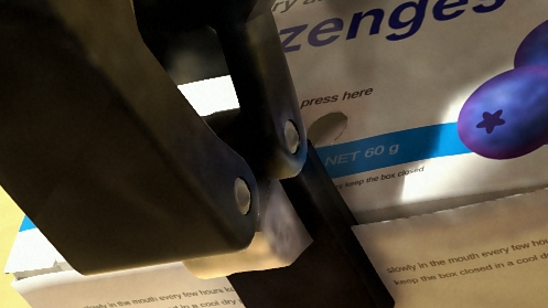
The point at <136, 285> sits 361 mm from the camera.
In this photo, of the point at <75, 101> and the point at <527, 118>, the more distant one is the point at <527, 118>.
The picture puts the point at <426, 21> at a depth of 361 mm.
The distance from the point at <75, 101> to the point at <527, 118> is 84 mm.
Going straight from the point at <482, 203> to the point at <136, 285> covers 66 mm.
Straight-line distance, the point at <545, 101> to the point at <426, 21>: 35 mm.
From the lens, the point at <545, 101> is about 333 mm away.
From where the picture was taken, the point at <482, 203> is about 326 mm away.
